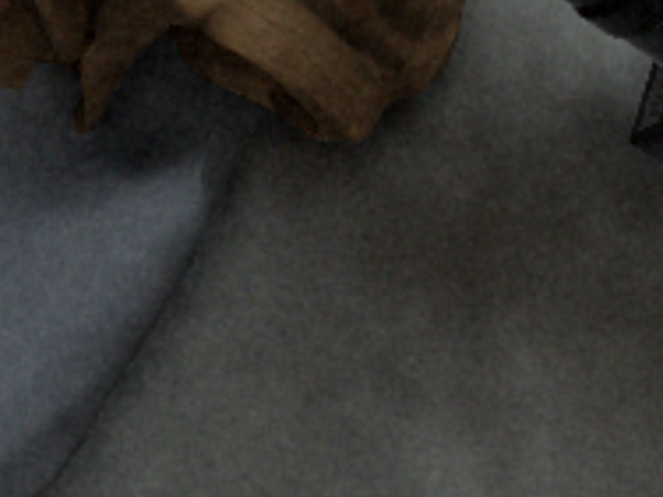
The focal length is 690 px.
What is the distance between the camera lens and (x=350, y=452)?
0.752 ft

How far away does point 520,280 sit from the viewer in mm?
243

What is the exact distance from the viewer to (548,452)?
0.774 ft

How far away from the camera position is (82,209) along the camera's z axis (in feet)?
0.705

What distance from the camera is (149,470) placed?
0.729 ft

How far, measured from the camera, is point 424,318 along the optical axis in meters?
0.240

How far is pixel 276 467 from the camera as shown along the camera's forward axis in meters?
0.228

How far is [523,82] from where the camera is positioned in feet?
0.840

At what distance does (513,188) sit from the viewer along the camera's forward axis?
248 millimetres
